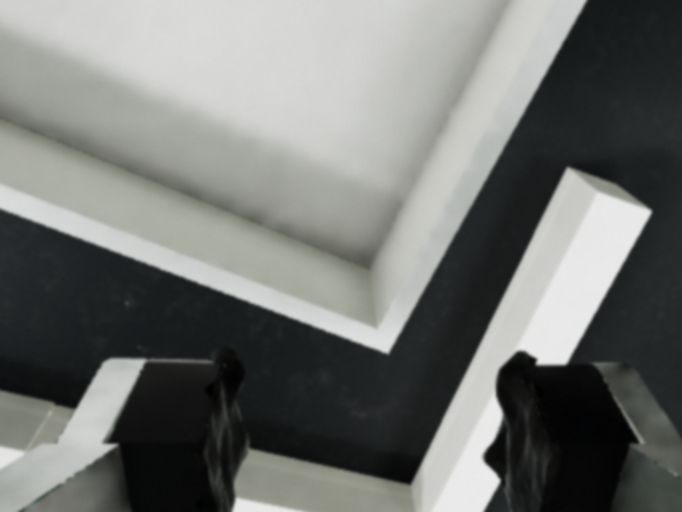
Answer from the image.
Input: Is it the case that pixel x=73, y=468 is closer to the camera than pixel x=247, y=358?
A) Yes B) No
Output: A) Yes
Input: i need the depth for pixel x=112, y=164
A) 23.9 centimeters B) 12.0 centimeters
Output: B) 12.0 centimeters
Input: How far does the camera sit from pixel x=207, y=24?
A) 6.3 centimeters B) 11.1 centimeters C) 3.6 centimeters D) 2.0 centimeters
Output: B) 11.1 centimeters
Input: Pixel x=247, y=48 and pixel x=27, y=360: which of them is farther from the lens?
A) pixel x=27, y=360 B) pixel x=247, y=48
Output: A) pixel x=27, y=360
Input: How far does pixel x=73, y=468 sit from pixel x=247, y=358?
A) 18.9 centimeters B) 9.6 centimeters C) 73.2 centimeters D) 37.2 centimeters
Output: A) 18.9 centimeters
